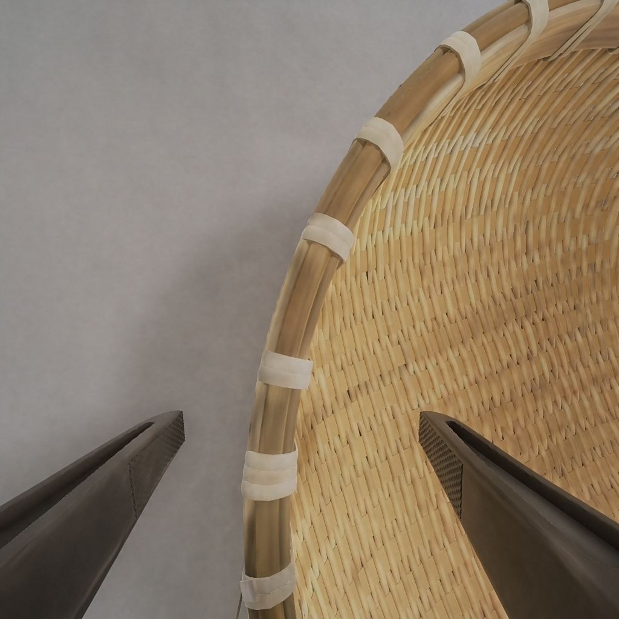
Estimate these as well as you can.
Query: To have my jaws aim straight at the spot at <529, 48>, which way in my camera view: up or down? Tell me briefly.
Result: Head up to aim at the spot at <529, 48>.
Query: My hand camera: how far up or down to the spot at <415, 223> from my aim, in centimeters? Tell me briefly.
Result: Just 6.4cm up.
Query: By how much, and which way, is the spot at <580, 365> off to the side of the gripper, in centimeters? Tell me briefly.
Result: I'd say 15.8cm right.
